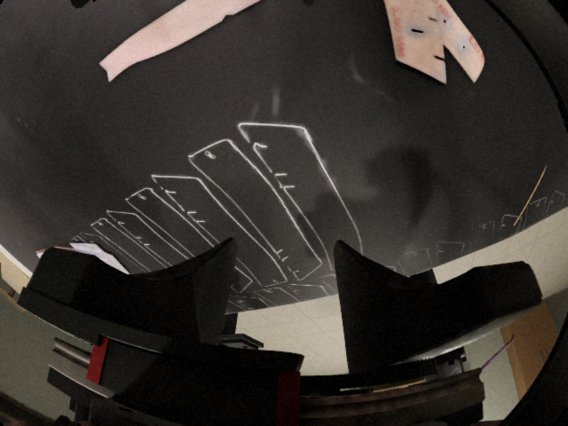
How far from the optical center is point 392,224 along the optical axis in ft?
0.859

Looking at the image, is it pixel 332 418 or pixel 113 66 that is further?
pixel 113 66

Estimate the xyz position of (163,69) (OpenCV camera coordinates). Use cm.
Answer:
(-9.4, -11.3, 15.1)

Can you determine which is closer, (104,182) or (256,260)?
(104,182)

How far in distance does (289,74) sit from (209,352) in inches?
6.98

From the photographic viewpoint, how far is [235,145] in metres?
0.201

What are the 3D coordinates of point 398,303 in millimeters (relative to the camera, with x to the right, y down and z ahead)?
(33, 26, 62)

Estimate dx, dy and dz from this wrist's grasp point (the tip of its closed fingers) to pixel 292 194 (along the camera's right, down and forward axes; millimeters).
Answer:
(8, -32, 94)

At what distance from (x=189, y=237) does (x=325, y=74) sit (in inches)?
9.52

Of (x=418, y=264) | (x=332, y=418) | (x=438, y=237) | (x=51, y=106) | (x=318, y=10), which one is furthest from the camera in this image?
(x=418, y=264)

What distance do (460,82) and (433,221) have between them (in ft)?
0.549

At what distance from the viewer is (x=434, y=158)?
0.647 feet

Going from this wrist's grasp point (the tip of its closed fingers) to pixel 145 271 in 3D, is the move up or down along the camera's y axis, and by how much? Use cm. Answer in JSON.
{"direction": "down", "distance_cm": 8.6}

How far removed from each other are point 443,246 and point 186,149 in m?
0.340

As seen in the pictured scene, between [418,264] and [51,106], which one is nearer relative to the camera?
[51,106]

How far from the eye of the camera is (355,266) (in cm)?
10.4

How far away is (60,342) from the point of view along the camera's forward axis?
2.8cm

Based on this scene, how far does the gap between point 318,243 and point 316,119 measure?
0.155m

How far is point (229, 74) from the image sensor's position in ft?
0.516

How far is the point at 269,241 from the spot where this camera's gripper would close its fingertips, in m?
0.149

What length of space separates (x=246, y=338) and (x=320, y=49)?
589 millimetres

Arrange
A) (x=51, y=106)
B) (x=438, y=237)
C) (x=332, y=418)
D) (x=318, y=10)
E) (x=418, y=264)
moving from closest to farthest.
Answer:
(x=332, y=418)
(x=318, y=10)
(x=51, y=106)
(x=438, y=237)
(x=418, y=264)

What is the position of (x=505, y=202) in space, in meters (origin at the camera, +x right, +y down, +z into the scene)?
(0.293, -0.014, 0.227)

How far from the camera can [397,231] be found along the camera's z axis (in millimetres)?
269

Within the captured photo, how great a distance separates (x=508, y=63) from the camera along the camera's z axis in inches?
4.61

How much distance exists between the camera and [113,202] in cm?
25.4

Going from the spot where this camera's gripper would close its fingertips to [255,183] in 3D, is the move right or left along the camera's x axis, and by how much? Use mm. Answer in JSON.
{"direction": "left", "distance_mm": 28}
